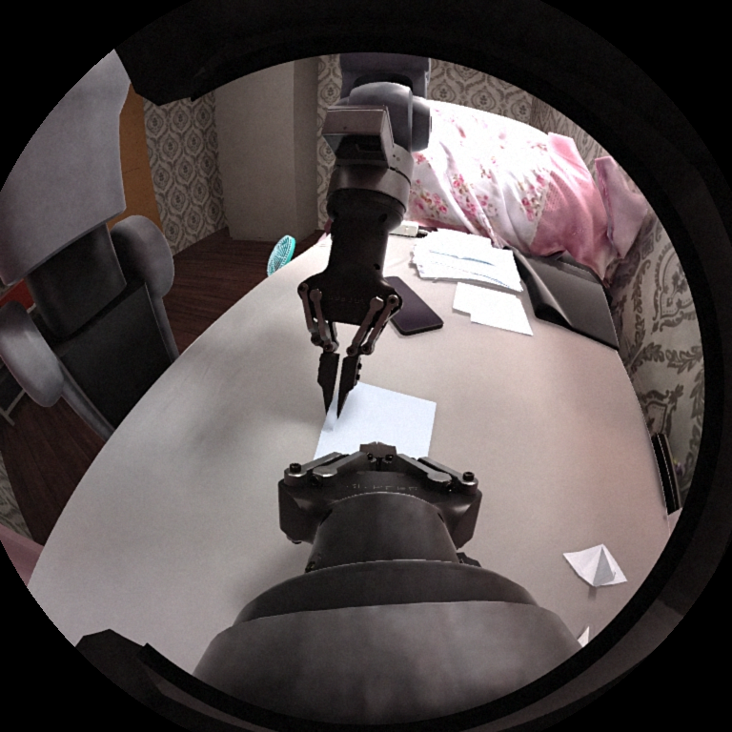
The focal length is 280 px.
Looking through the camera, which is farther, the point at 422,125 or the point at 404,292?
the point at 404,292

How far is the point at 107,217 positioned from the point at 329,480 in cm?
32.8

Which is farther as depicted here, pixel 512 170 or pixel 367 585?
pixel 512 170

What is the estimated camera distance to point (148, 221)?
0.26 metres

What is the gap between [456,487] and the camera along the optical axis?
0.11 meters

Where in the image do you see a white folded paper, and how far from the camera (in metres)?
(588, 568), 0.147 metres

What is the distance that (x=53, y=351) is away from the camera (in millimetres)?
173

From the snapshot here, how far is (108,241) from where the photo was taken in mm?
204

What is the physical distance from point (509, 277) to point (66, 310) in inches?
27.55

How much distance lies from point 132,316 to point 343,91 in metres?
0.37

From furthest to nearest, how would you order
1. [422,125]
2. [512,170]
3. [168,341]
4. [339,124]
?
[512,170] → [168,341] → [422,125] → [339,124]

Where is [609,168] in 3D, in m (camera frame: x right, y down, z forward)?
(0.686, -0.557, 0.424)

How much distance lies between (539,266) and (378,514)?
2.329 ft

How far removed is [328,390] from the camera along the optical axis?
0.25m

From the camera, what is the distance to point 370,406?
0.28 metres

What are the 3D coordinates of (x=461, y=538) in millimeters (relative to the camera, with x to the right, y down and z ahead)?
(42, 75, 100)

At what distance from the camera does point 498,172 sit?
0.52 m

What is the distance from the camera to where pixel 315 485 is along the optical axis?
0.362 ft
